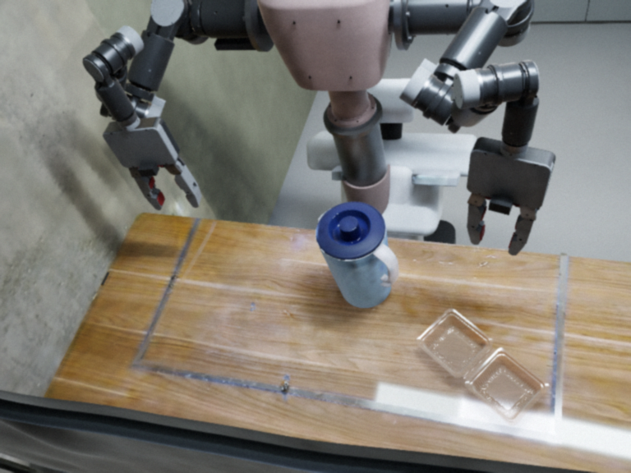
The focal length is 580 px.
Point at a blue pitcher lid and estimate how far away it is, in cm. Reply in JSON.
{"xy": [361, 234], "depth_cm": 132.7}
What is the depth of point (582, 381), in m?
1.29
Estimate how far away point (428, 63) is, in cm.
117.0
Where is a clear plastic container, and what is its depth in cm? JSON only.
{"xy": [455, 351], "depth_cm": 138.4}
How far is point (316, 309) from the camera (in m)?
1.53
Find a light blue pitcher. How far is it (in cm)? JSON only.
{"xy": [363, 274], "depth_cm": 134.0}
